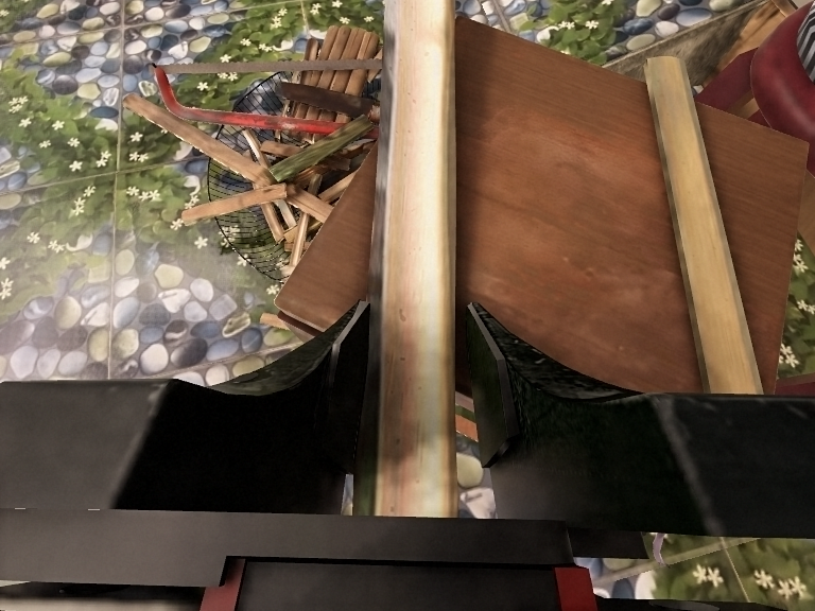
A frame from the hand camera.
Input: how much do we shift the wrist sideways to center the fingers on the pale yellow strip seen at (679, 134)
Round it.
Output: 14 centimeters to the right
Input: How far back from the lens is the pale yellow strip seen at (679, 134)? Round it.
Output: about 18 centimeters
